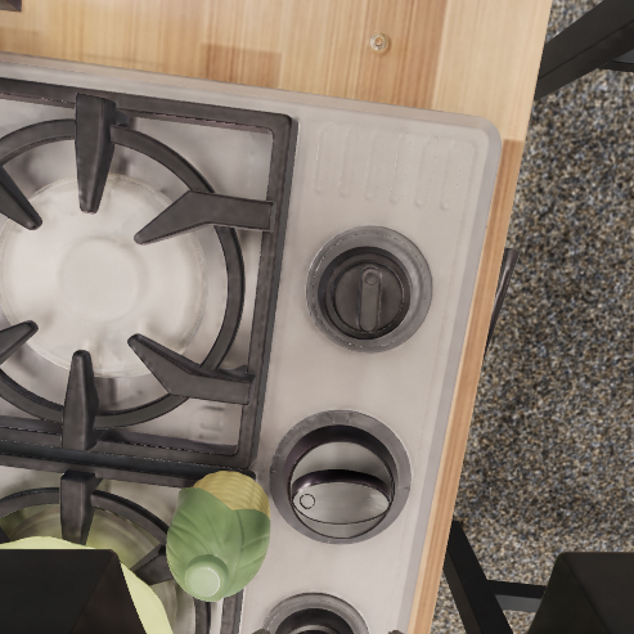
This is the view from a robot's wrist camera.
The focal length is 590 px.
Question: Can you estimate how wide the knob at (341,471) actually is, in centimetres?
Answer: The knob at (341,471): about 4.7 centimetres.

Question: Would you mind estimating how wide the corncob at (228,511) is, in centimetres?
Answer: That'd be about 3.6 centimetres.

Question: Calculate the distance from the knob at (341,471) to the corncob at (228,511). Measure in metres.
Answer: Just about 0.051 metres.

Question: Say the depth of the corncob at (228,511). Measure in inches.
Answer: 8.0 inches from the camera.

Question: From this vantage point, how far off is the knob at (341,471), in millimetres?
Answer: That's 232 millimetres.

